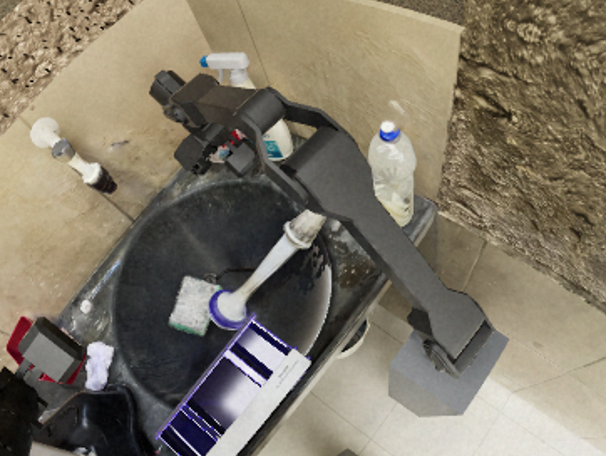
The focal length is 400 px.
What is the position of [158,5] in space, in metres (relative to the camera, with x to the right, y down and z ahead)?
(-0.245, -0.384, 0.575)

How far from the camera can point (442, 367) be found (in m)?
0.464

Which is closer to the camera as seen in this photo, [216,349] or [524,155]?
[524,155]

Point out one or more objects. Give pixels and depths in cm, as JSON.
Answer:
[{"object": "purple plastic container", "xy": [203, 435], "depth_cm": 56.0}, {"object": "sponge", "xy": [198, 294], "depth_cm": 83.7}, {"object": "cream tap", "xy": [102, 178], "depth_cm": 49.8}]

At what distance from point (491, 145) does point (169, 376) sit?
68.6 cm

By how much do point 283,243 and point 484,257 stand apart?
370mm

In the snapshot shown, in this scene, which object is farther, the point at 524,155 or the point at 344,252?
the point at 344,252

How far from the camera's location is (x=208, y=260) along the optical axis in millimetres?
882

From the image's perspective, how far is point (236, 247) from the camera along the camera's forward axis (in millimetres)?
881

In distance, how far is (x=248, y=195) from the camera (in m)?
0.817

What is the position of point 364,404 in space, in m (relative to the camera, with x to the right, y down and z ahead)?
(0.223, 0.635, 1.315)

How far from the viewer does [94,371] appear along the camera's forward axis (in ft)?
2.082

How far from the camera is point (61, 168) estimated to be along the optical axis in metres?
0.586

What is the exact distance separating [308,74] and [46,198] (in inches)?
19.37

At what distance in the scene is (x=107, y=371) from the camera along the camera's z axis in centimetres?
65.7

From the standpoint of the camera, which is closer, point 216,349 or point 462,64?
point 462,64

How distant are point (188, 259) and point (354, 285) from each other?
415mm

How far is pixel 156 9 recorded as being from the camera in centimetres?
57.6
